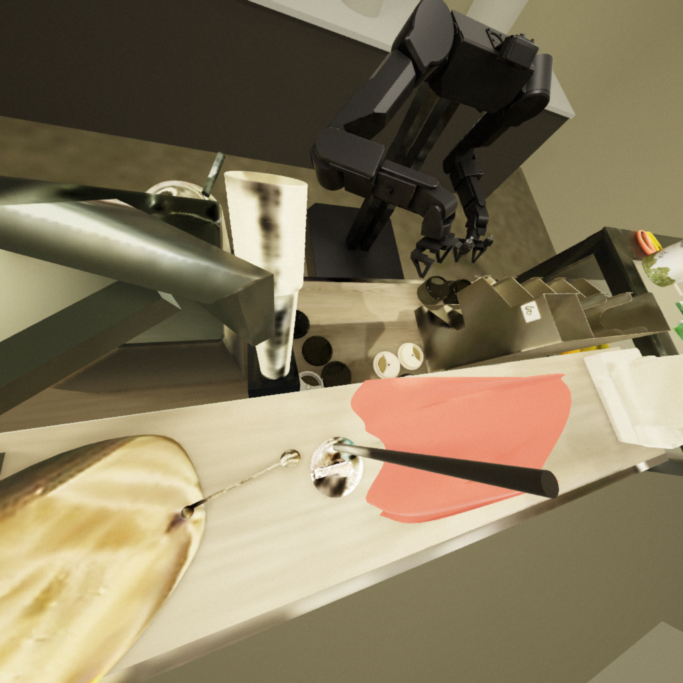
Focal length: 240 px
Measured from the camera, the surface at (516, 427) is 191 mm away.
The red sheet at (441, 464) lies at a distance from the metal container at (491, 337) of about 541 mm.
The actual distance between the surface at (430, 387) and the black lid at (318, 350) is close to 534 mm.
